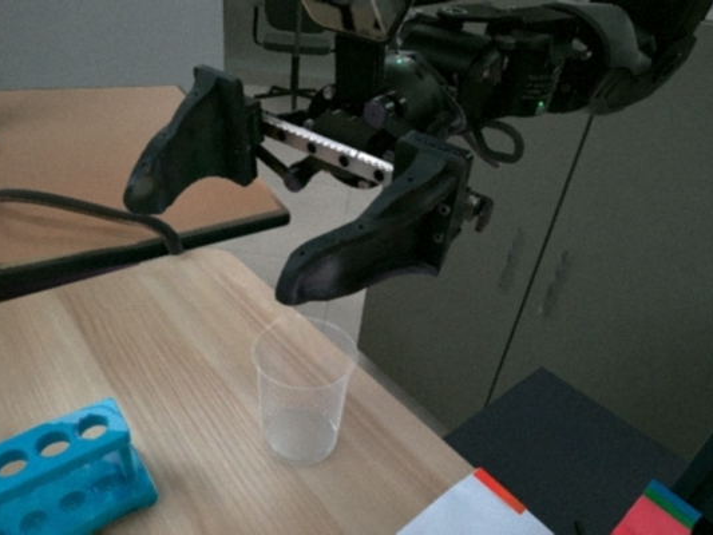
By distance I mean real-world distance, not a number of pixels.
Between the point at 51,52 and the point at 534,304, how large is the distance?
64.26 inches

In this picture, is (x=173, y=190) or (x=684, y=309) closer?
(x=173, y=190)

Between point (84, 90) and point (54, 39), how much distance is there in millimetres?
701

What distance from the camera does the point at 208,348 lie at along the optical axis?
0.488m

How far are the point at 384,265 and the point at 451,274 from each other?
101.3 cm

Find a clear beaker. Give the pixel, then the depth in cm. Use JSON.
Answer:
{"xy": [294, 393], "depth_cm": 34.2}

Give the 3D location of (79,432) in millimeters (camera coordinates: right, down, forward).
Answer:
(-172, 102, 310)

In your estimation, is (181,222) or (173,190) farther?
(181,222)

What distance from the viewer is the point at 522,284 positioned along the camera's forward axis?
1062 millimetres

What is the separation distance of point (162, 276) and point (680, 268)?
77.1 cm

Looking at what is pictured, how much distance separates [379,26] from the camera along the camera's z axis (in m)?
0.209

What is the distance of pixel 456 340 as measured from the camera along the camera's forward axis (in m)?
1.247

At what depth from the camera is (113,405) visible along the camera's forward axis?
1.065 ft

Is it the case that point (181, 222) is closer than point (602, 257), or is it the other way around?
point (181, 222)

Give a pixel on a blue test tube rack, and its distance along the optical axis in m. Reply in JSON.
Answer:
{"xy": [55, 503], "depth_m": 0.324}

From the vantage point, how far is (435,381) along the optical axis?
1346mm

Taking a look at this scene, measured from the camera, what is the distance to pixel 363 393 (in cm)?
46.5

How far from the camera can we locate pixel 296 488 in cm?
37.6

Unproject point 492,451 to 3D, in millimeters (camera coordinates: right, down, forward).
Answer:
(184, 250, 708)
